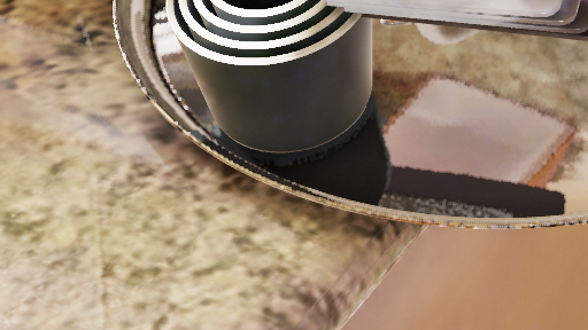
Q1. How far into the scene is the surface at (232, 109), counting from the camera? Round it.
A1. roughly 63 cm

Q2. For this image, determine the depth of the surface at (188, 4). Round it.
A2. roughly 63 cm

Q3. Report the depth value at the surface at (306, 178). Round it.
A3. roughly 65 cm

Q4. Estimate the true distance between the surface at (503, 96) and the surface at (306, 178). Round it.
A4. roughly 9 cm

